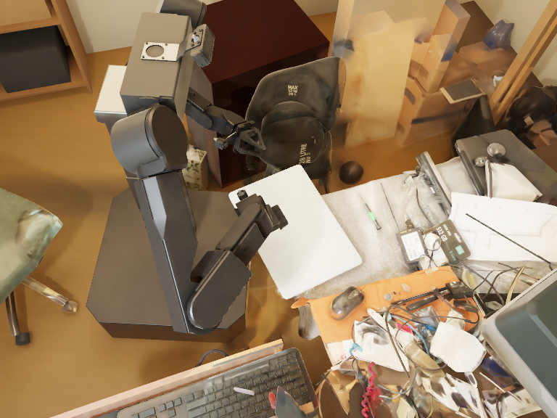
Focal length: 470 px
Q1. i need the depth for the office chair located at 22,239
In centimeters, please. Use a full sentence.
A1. Seen from the camera, the office chair located at 22,239 lies at a depth of 172 centimetres.

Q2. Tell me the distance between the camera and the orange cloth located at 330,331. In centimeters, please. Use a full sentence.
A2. Along the camera's viewing axis, the orange cloth located at 330,331 is 114 centimetres out.

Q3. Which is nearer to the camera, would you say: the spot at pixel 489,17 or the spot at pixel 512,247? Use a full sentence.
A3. Of the spot at pixel 489,17 and the spot at pixel 512,247, the one in front from the camera's view is the spot at pixel 512,247.

